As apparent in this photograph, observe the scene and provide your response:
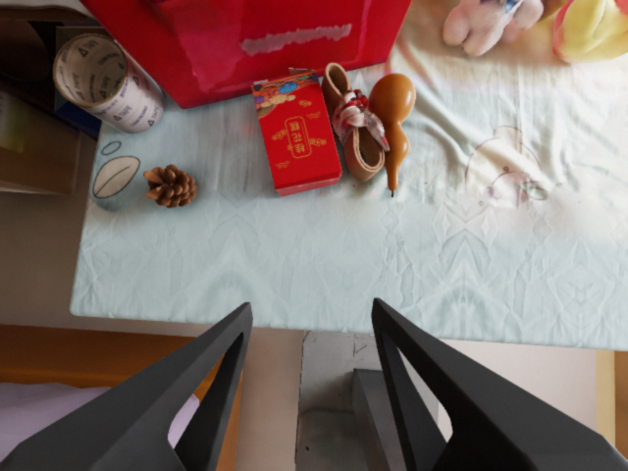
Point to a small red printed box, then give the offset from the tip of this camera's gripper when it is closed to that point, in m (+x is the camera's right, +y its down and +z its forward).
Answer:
(298,134), offset (-0.015, -0.150, 0.107)

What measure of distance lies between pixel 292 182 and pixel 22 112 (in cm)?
136.4

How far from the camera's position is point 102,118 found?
0.228 m

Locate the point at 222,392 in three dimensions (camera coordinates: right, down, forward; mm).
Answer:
(-38, 65, 84)

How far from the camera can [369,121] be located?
216 millimetres

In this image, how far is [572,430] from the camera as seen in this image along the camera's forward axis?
0.038 m

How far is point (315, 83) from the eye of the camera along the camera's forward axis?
0.222m

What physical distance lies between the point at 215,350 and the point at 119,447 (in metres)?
0.034

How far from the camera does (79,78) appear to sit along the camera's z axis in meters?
0.231

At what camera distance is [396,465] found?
1.337ft

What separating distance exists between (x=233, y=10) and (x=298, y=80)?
0.076 metres

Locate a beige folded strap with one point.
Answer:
(357,126)

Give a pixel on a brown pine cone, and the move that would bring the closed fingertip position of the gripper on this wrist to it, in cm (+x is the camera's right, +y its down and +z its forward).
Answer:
[173, 186], offset (-15.9, -9.6, 11.8)

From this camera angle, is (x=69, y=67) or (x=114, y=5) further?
(x=69, y=67)

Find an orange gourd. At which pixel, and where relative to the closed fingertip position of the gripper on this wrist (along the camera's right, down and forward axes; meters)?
(392, 103), offset (0.085, -0.182, 0.104)

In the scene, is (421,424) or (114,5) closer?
(421,424)

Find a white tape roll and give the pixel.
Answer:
(128, 107)

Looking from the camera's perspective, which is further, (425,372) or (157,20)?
(157,20)

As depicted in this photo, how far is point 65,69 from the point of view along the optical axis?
217 millimetres

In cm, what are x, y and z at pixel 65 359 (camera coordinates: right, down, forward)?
(-89.7, 44.7, 72.6)

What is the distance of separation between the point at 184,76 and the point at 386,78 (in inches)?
8.48

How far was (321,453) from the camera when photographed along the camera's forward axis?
0.580 m
